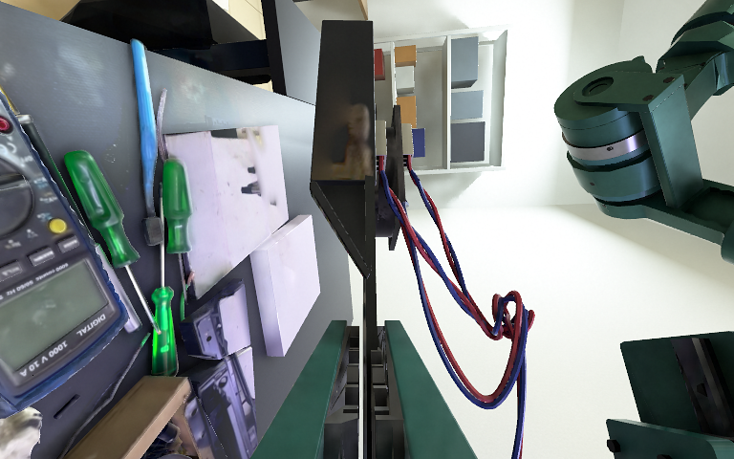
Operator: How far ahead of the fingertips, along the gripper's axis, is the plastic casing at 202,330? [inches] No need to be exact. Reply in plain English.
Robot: The remaining forward travel before the fingers are even with the plastic casing at 202,330 is 9 in.
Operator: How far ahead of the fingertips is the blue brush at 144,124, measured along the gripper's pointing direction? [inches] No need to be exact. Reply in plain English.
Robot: Projected onto the approach axis, the distance from the fingertips to the blue brush at 144,124 comes to 8 in.
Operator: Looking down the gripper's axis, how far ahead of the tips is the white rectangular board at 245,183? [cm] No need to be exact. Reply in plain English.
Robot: Along where the gripper points, the separation between its tips and the white rectangular board at 245,183 is 38 cm.
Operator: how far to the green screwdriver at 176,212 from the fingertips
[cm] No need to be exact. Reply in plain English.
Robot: The straight-line distance between the gripper tips and the green screwdriver at 176,212 is 29 cm.
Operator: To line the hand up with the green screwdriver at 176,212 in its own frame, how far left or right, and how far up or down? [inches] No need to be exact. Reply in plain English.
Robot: The in-plane displacement from the gripper axis to the green screwdriver at 176,212 amounts to 7 in to the left and 2 in up.
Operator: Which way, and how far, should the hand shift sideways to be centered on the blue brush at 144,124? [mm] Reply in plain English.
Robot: The side-to-side move that centers the gripper on the blue brush at 144,124 is 198 mm to the left.
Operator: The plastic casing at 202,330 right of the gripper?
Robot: no
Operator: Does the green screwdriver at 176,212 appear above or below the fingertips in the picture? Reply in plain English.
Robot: The green screwdriver at 176,212 appears above the fingertips in the picture.
